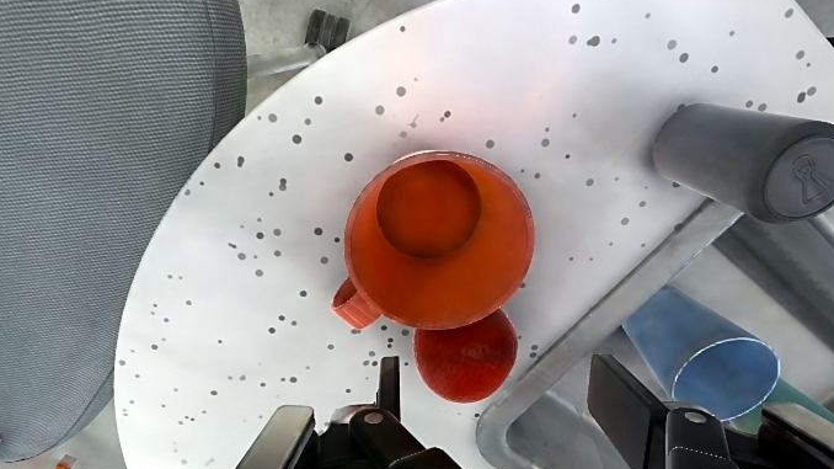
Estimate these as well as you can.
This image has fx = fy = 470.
the orange-red cup at (418, 259) left or right of hand: left
L/R of the spot at (262, 412) w.r.t. gripper: left
the spot at (816, 346) sideways correction (cm): right by 22.7
